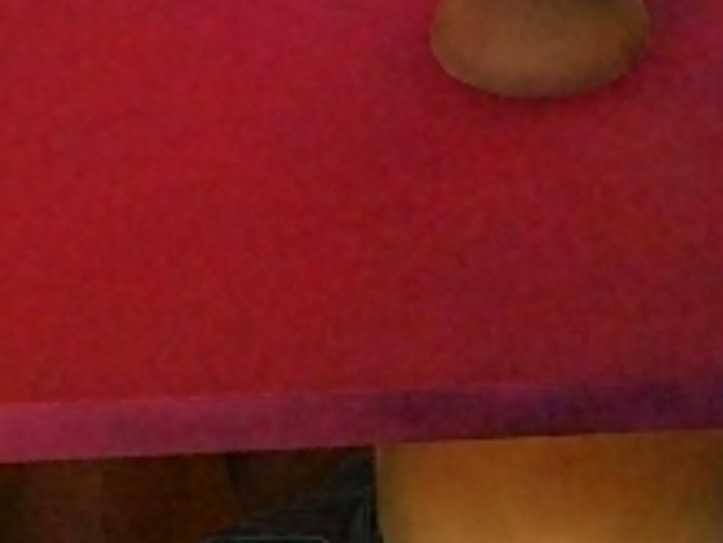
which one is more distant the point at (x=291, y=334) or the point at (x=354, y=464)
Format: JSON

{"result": "point at (x=354, y=464)"}

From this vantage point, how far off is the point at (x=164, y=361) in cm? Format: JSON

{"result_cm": 8.8}

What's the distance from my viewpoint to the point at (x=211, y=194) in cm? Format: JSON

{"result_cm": 10.2}

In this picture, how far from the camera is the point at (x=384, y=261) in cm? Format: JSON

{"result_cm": 9.3}

